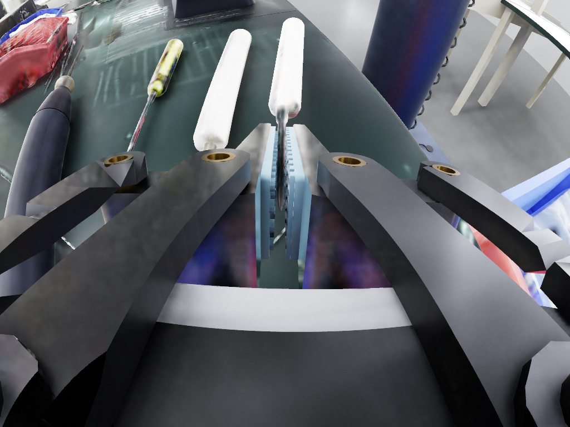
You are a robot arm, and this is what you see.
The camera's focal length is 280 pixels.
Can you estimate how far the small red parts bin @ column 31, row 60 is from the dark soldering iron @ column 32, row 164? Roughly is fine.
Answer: 0.22 metres.
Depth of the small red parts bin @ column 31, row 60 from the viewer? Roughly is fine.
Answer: 0.18 metres.
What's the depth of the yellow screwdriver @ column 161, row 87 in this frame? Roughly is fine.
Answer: 0.17 metres.
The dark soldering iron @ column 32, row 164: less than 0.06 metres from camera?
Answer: Nope.
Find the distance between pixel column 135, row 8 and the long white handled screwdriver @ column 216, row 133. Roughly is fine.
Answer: 0.35 metres.
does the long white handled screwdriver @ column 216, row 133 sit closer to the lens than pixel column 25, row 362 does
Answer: Nope.
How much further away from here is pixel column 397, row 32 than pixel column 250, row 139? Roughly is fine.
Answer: 0.29 metres.
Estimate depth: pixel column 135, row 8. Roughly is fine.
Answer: 0.28 metres.
